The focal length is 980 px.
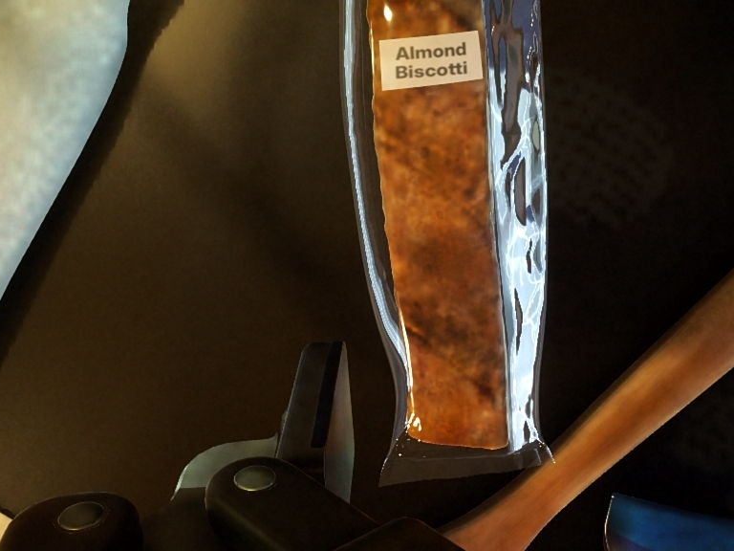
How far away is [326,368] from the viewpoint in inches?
5.64

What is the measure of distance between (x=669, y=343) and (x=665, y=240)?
2.5 centimetres

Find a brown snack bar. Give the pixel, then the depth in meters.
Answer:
(446, 266), 0.216 meters

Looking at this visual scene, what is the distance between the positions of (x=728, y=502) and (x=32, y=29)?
0.675 feet

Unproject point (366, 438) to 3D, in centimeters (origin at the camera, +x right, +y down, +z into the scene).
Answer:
(0.0, 4.3, 25.6)

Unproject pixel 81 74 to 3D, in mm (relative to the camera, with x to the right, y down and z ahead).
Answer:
(-59, -42, 205)

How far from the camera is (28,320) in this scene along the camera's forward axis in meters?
0.248

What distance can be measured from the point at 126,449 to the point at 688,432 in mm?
147

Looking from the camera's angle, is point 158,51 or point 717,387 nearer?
point 158,51

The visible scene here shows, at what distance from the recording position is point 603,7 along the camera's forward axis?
0.706 ft

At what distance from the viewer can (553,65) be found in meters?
0.220

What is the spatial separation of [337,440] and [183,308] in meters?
0.116

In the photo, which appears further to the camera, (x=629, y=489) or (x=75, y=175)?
(x=629, y=489)

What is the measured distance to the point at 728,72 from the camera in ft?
0.718

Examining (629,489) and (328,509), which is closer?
(328,509)

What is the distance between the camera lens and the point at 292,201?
234mm

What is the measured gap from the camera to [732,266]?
0.771 ft

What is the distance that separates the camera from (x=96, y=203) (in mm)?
237
